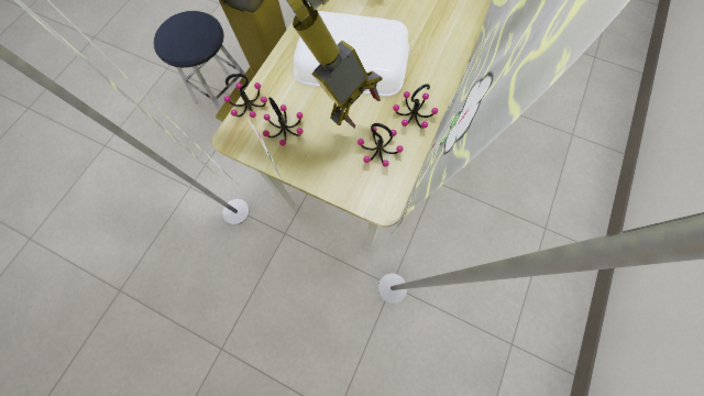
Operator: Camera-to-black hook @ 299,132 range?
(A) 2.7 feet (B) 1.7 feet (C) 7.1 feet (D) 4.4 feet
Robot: A
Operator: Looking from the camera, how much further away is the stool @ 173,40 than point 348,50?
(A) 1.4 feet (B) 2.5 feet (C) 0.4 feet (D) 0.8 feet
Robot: B
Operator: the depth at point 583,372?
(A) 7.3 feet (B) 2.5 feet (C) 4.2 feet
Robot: C
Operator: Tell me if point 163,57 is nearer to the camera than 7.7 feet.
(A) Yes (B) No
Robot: A
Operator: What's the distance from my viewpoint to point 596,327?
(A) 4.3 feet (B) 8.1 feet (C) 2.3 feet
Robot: A
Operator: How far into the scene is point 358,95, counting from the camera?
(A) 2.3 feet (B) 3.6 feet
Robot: A
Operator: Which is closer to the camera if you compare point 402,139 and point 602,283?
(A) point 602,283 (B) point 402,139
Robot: B
